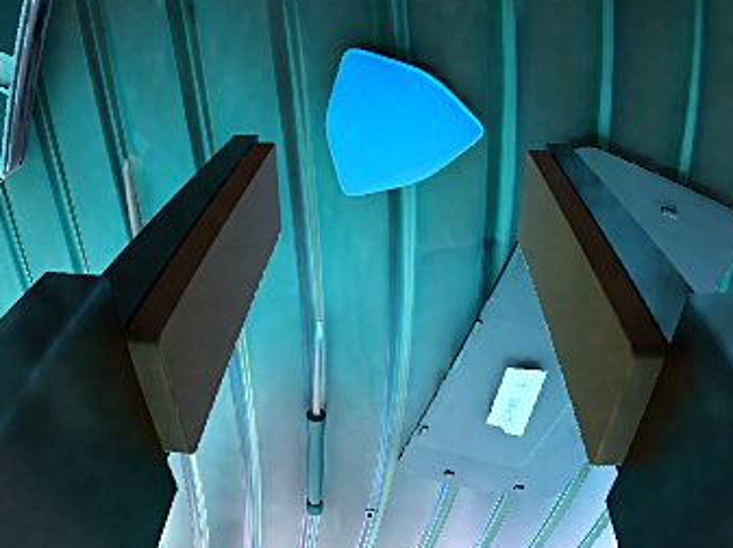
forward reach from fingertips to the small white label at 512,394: 2.9cm
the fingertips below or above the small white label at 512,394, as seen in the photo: above
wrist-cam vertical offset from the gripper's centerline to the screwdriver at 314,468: down by 10.1cm
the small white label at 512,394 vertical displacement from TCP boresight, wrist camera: down by 7.1cm
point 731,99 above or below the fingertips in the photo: above
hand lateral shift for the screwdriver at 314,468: left by 2.6cm
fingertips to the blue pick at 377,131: 3.1cm
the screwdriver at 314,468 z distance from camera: 15.6cm
